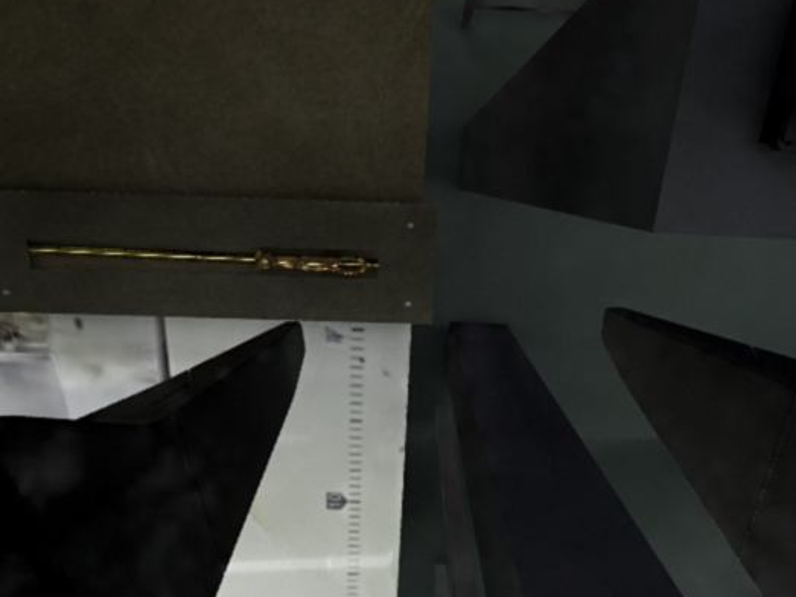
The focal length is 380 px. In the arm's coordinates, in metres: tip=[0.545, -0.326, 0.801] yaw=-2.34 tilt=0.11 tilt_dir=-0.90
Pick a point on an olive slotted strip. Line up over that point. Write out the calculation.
Olive slotted strip: pixel (11, 280)
Where the gripper would land: (416, 198)
Error right in the image: about -0.191 m
Error up in the image: about 0.009 m (measured in the arm's xy plane; from this camera angle, the point appears below the landing spot)
Image right, in the arm's axes = (cos(yaw), sin(yaw)) = (cos(-2.34), sin(-2.34)) = (-0.696, -0.718)
Image up, in the arm's axes = (-sin(yaw), cos(yaw)) = (0.718, -0.696)
Move = error right * image right + error up * image up = -0.191 * (-0.696, -0.718) + 0.009 * (0.718, -0.696) = (0.139, 0.131) m
New position = tip + move = (0.545, -0.326) + (0.139, 0.131) = (0.684, -0.195) m
Length of the move = sqrt(0.139^2 + 0.131^2) = 0.191 m
Lined up before the move (within 0.02 m)? 0.191 >= 0.02, so no
